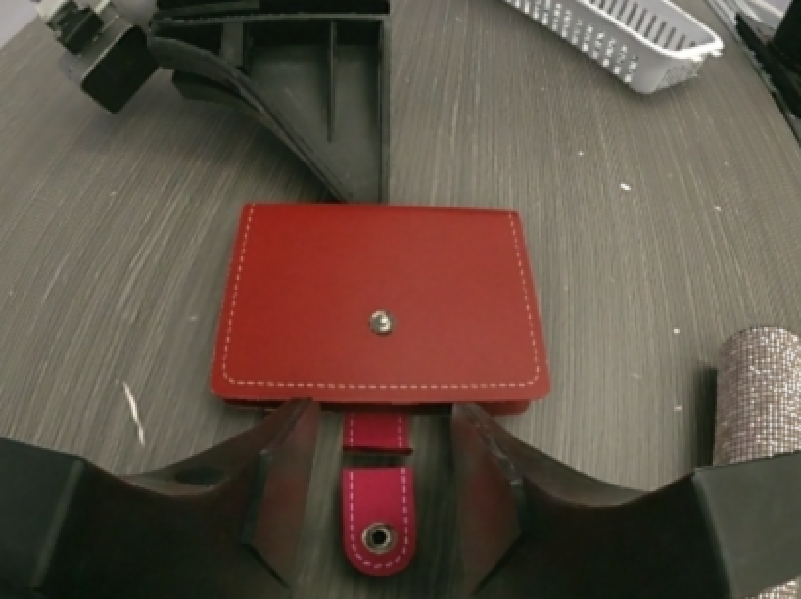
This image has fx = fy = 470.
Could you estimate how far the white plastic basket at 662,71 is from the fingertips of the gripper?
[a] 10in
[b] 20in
a
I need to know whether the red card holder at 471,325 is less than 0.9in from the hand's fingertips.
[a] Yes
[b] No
b
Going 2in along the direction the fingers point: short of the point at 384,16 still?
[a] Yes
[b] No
a
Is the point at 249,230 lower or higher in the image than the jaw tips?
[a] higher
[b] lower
a
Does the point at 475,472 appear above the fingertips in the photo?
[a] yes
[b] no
b
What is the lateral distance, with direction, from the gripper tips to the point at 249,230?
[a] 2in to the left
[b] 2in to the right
a
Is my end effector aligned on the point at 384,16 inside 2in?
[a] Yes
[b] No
b
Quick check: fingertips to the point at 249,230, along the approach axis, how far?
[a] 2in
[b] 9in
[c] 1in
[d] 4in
a
